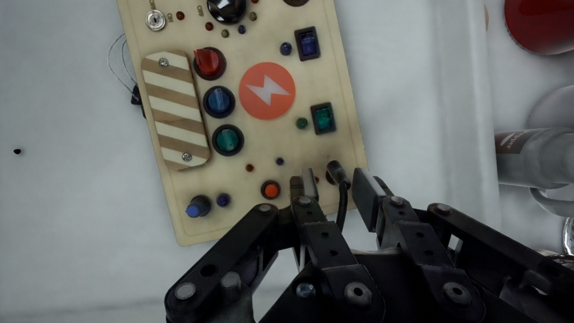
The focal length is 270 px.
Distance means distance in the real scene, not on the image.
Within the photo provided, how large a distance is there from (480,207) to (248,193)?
0.580 ft

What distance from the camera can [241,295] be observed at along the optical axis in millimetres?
84

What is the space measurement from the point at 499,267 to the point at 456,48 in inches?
6.98

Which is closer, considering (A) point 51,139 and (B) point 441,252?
(B) point 441,252

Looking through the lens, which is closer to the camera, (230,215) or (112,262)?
(230,215)

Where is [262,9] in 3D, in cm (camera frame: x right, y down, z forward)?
(-1.7, -10.8, 19.0)

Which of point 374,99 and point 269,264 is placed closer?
point 269,264

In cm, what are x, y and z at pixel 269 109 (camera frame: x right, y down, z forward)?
(-1.3, -3.7, 19.4)

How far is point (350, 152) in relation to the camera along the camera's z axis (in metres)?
0.20

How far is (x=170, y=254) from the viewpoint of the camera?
0.23 metres

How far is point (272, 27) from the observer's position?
19.0 centimetres

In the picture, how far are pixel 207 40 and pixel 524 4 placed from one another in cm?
24.2

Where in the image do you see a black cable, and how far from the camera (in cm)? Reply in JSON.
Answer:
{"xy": [342, 203], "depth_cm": 15.1}

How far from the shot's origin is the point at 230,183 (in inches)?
7.73

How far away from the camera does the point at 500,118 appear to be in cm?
23.2

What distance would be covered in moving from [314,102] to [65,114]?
20.7cm

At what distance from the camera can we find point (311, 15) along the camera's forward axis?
0.624 ft

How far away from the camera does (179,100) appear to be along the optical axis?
0.19 metres
